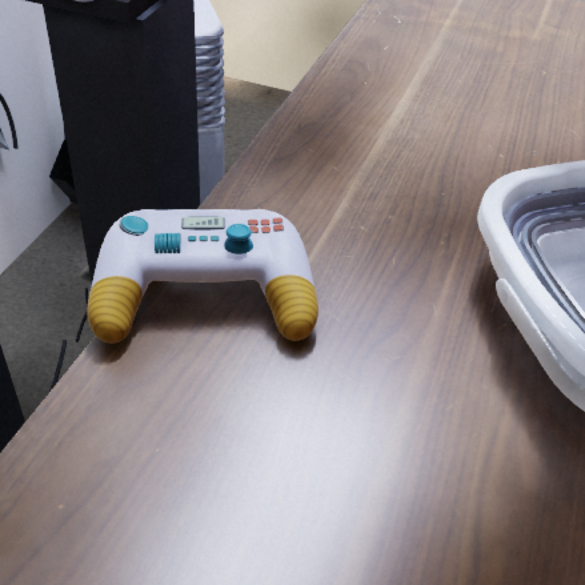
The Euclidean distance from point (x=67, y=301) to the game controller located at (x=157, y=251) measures 133.6 cm.
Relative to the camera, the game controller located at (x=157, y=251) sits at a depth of 51.4 cm.
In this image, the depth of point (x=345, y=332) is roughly 53.5 cm.
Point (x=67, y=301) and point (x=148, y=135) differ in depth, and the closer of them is point (x=148, y=135).
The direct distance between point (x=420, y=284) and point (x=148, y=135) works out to 55.7 cm.
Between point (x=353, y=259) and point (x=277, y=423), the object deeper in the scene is point (x=353, y=259).
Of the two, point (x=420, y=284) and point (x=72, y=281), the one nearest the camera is point (x=420, y=284).
